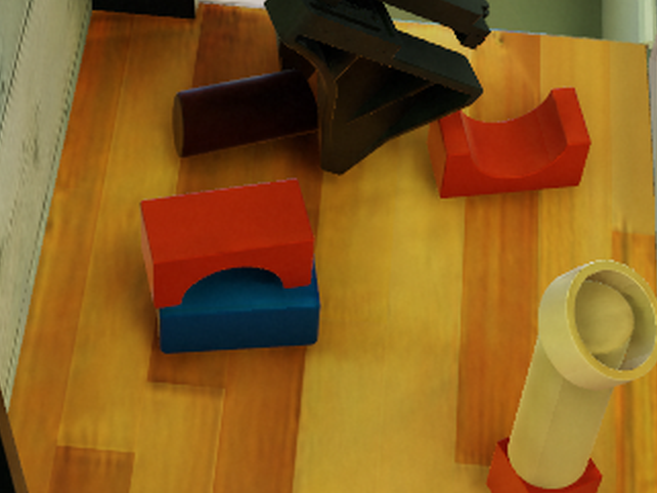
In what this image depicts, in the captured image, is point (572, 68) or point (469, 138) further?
point (572, 68)

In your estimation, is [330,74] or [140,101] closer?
[330,74]

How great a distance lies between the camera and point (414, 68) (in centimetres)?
71.7

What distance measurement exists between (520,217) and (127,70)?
18.1 cm

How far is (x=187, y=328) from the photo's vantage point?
724 mm

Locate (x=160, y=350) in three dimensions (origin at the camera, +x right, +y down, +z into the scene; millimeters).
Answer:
(-65, 40, 740)

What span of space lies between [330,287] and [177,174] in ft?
0.275

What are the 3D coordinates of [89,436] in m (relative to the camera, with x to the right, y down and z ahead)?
(-0.090, 0.071, 0.716)

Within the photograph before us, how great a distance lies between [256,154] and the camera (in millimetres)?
801

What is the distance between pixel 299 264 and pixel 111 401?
3.52 inches

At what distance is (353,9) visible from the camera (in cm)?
69.8

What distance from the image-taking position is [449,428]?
72.7cm

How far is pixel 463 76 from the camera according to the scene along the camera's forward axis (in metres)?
0.739

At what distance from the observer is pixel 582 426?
64.4cm

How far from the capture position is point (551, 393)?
24.84 inches

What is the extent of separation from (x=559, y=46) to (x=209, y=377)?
0.232 m

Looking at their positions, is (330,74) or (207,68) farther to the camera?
(207,68)
